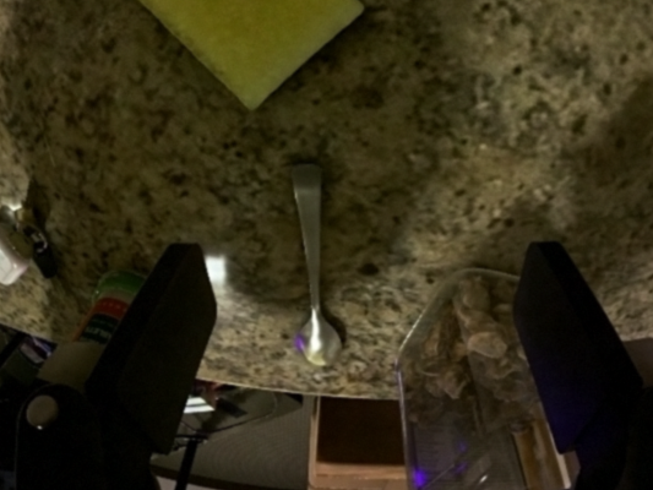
Roughly how far is the metal spoon @ (322, 347) from the surface at (70, 103) in the actual scene in centimeters?
=> About 22.9cm.
The surface at (70, 103) closer than the keys @ (28, 221)?
=> Yep.
For this image, determine the depth of the surface at (184, 327). (Unit: centimeters)
=> About 7.0cm.
What's the z-distance of the metal spoon @ (322, 347) from the camera in centimeters?
=> About 27.2cm.
What's the distance to the surface at (364, 428) from the camera position in centimeters?
=> About 113.0cm.
